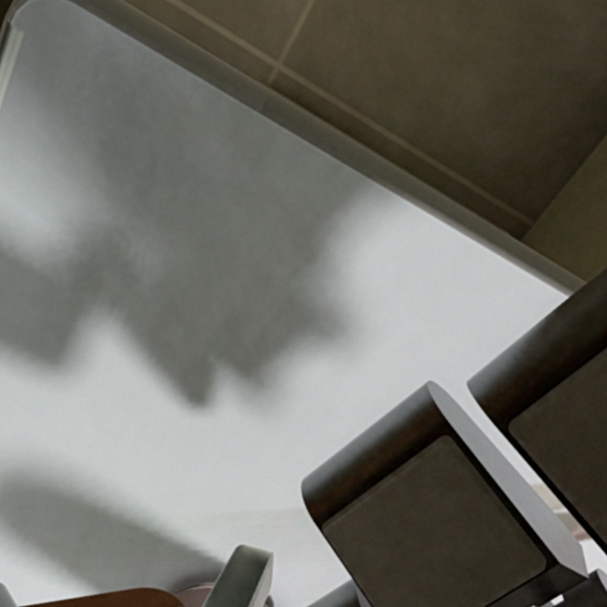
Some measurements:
In this picture, how far from the camera is the grey bent bar at x=239, y=581?
0.130 meters

Depth of pixel x=371, y=518 from the viewer?
0.095 meters

Which of pixel x=493, y=129 and pixel x=586, y=299 is at the greater distance from the camera?
Pixel x=493, y=129

Pixel x=533, y=129 — depth?
0.897 meters

distance camera pixel x=544, y=165
0.921 meters

Depth estimate for pixel x=218, y=5, please.
0.816 meters

